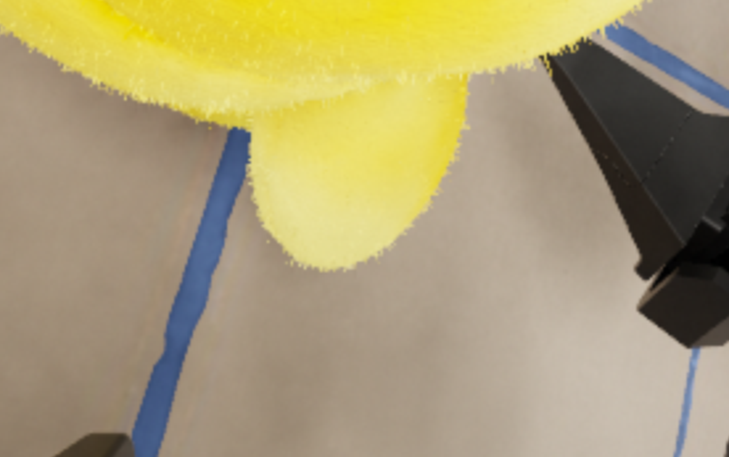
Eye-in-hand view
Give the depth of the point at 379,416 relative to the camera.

12.7 in or so.

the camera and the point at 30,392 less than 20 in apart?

Yes

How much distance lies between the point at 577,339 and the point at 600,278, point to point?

I get 1.1 in.

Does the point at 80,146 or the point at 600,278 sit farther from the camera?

The point at 600,278 is further.

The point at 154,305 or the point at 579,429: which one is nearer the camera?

The point at 154,305 sits closer.

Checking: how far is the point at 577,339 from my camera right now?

Its depth is about 14.7 in.

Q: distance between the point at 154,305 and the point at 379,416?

I get 3.6 in.

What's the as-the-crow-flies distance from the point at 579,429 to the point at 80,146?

Roughly 9.0 in.

